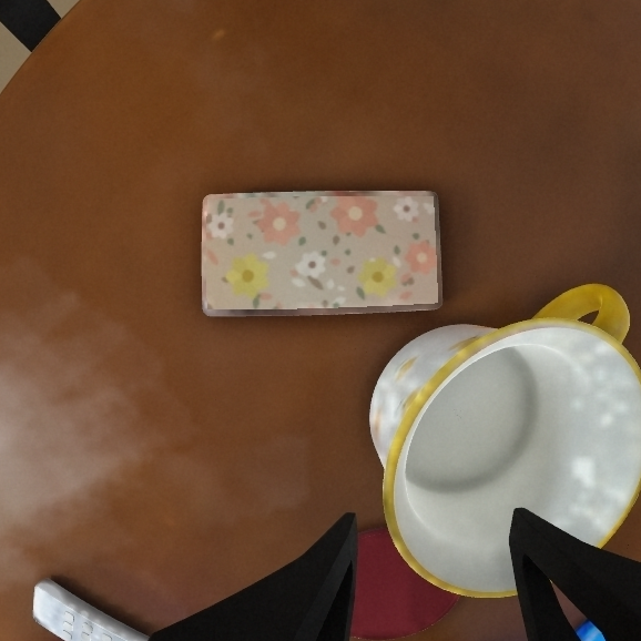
1. Who is nearer to the camera, the white remote control seen at (104, 633) or the spot at pixel (413, 549)?
the spot at pixel (413, 549)
2. Compute the depth of the white mug seen at (548, 429) in camera coordinates.
176 millimetres
3. Which object lies further away from the lens, the floral rectangular case seen at (261, 258) or the spot at pixel (417, 629)?
the spot at pixel (417, 629)
4. How far away does the spot at pixel (522, 411) sit from the point where this was shot?
195 millimetres
5. what depth is the spot at pixel (428, 579) at
114 millimetres
6. Please estimate how far the white mug seen at (548, 429) lies from the white remote control seen at (104, 633).
293 millimetres
7. How far is the spot at pixel (428, 579) to the floral rectangular case seen at (261, 258)?
139 millimetres
8. Depth of the spot at pixel (313, 306) from the viewer?
177 millimetres
